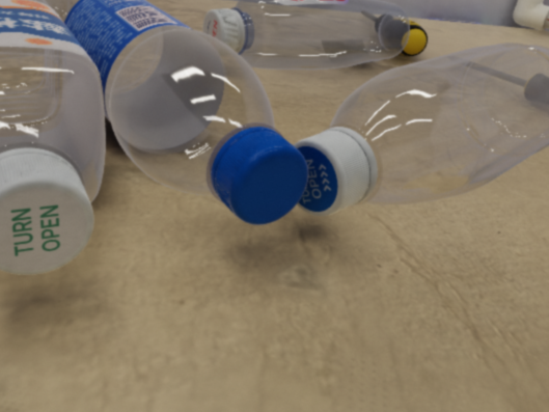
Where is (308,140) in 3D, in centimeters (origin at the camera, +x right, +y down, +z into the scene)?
(1.2, -2.3, 19.2)

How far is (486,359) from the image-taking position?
169mm

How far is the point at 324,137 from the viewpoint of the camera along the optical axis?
0.636 feet

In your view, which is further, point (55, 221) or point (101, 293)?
point (101, 293)

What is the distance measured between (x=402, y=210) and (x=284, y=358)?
0.114 meters

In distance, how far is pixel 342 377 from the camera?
0.153m

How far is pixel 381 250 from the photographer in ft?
0.699

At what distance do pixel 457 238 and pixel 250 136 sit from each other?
0.109 m

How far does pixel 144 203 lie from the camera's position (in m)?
0.215

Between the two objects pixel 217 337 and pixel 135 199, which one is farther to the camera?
pixel 135 199

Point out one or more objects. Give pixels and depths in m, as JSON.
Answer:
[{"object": "large clear plastic bottle", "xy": [467, 92], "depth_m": 0.223}]

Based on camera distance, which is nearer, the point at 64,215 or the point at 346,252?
the point at 64,215

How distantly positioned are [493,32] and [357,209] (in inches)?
23.55

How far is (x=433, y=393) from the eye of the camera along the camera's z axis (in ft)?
0.502

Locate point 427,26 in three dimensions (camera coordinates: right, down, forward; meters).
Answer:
(0.195, -0.230, 0.690)

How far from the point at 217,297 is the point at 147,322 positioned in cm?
2.5

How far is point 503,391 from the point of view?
0.158 m

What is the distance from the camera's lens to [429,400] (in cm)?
15.1
